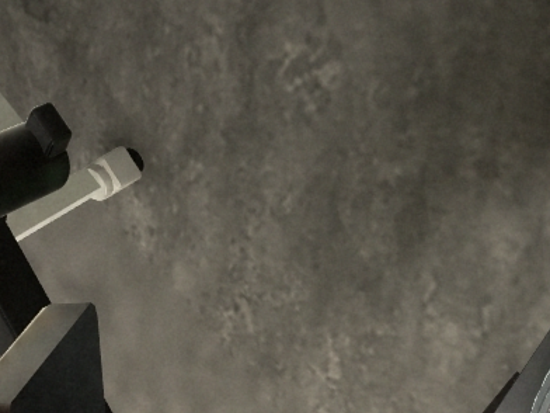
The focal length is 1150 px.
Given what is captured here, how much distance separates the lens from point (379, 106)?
63.58 inches

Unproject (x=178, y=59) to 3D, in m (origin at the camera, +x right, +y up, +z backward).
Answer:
(-0.146, 0.226, -1.815)

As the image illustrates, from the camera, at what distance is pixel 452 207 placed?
1613 mm

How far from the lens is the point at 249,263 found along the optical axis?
1924 mm

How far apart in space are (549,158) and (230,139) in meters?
0.548

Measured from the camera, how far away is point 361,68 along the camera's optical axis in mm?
1606

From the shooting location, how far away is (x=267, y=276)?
1910 mm

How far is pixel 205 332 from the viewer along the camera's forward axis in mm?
2074

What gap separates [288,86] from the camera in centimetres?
170.3

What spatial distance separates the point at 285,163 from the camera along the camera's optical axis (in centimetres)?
177.4

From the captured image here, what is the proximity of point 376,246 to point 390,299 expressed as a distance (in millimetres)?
92

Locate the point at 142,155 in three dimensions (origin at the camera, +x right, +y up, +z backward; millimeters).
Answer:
(-219, 85, -1966)

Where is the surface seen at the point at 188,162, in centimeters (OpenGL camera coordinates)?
(-13.8, 7.1, -190.4)

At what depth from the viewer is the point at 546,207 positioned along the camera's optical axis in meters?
1.515
